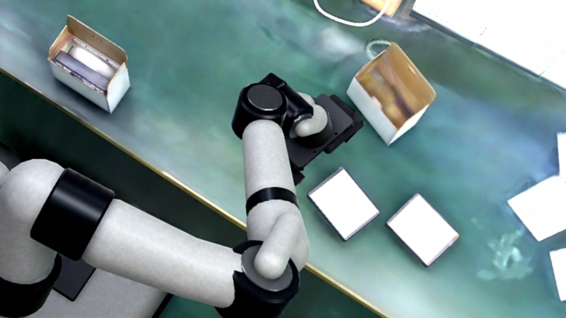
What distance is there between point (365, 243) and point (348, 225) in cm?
5.3

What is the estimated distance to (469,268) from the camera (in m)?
2.083

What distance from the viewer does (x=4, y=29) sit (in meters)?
2.108

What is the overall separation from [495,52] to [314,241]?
0.409m

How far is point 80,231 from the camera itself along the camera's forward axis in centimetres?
147.5

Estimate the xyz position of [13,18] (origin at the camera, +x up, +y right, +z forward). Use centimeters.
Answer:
(21.7, -41.4, 211.2)

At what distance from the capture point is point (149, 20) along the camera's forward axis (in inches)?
83.70

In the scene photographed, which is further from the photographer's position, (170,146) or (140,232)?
(170,146)

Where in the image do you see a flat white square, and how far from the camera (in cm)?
(538, 210), 210.5 cm

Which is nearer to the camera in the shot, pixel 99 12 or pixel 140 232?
pixel 140 232

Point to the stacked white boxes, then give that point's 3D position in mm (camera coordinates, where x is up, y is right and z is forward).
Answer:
(430, 13), at (223, 227, 2106)

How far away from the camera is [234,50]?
2.126 m

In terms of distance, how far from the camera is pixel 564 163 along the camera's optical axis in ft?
6.963

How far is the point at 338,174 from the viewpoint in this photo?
205.9cm

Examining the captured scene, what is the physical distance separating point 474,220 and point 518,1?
1.115 feet

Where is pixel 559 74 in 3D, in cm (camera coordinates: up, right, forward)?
(12.9, 42.2, 209.3)

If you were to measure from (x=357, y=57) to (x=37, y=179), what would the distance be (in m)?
0.783

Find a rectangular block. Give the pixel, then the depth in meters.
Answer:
(429, 242), 2.048 meters

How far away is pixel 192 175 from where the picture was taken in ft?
6.832
